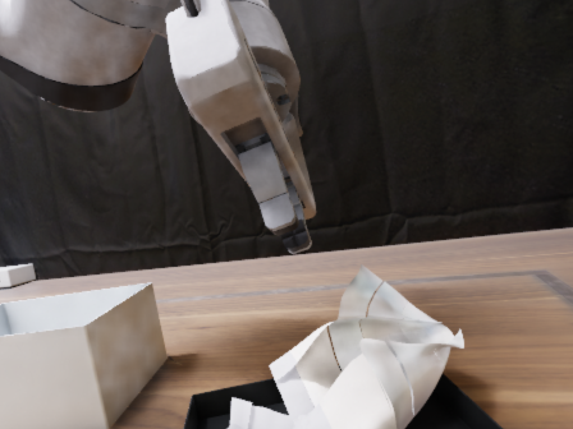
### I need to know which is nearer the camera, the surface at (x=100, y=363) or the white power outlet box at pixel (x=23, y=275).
The surface at (x=100, y=363).

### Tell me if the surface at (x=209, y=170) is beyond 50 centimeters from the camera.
Yes.

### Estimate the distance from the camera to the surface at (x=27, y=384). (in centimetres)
26.4 centimeters.

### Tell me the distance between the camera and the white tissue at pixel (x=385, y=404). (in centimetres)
19.4 centimeters.

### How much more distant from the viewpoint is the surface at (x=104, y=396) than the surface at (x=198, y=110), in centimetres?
8.0 centimeters.

